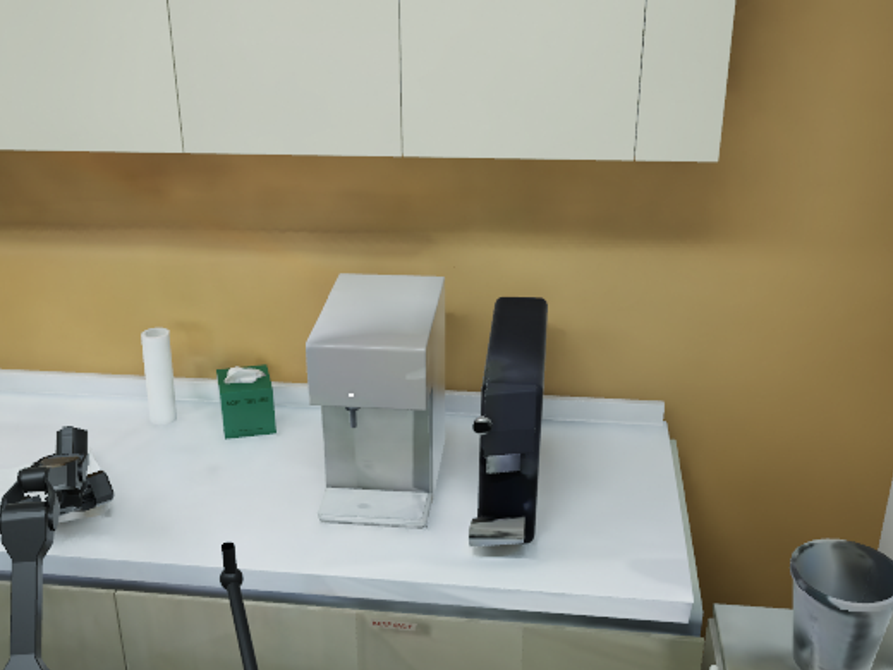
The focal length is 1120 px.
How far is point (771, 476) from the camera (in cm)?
247.9
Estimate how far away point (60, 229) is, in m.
2.482
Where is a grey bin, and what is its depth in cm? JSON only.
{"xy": [832, 626], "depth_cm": 191.1}
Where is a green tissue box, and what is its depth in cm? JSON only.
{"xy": [239, 394], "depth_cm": 239.9}
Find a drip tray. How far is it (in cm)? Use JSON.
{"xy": [370, 505], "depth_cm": 215.3}
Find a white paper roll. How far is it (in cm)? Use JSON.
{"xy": [162, 389], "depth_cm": 246.6}
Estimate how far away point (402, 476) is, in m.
2.182
